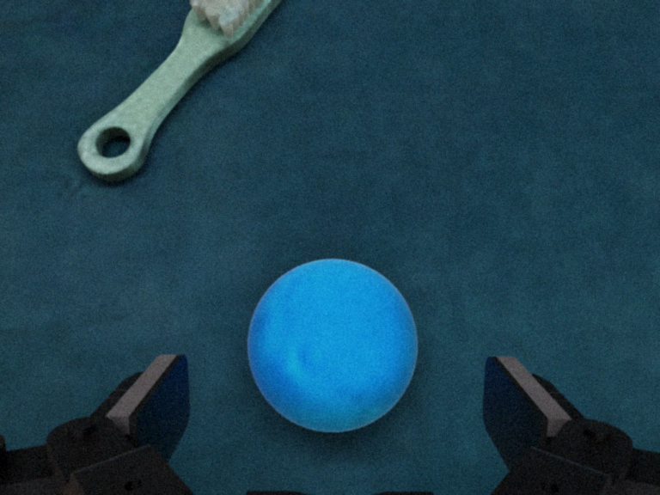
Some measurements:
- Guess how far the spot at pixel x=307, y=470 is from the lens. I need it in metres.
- 0.203 metres.
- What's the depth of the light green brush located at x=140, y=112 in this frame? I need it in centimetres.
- 24.7 centimetres.
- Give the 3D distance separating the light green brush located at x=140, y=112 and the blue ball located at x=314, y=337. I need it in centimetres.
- 15.8 centimetres.
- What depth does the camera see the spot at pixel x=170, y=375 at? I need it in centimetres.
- 12.7 centimetres.
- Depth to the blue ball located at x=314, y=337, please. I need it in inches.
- 6.2 inches.
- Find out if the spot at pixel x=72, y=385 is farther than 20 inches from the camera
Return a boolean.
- False
